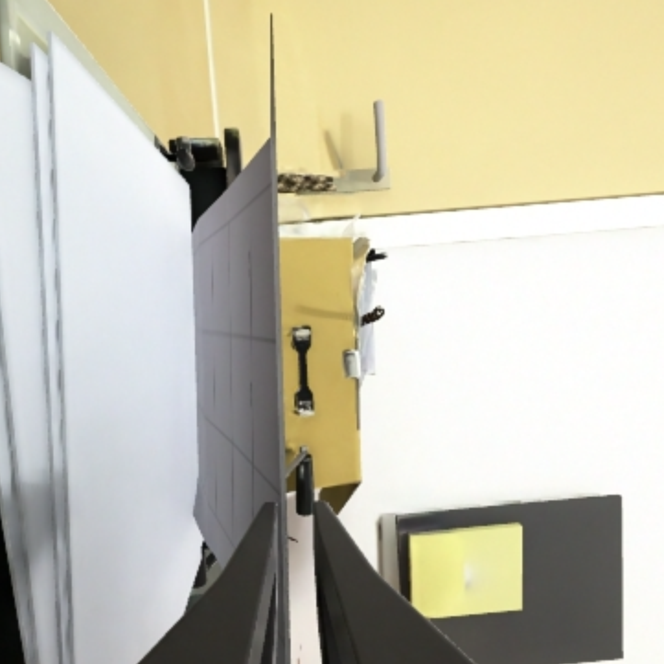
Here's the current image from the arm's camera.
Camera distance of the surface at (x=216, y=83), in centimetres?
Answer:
~79.8 centimetres.
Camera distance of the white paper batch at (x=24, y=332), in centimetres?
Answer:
~12.3 centimetres.
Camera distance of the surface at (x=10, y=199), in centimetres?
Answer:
~11.8 centimetres.
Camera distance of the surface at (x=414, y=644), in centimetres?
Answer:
~5.1 centimetres.
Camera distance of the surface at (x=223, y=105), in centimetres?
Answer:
~80.3 centimetres.
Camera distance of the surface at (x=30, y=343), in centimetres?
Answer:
~12.6 centimetres.
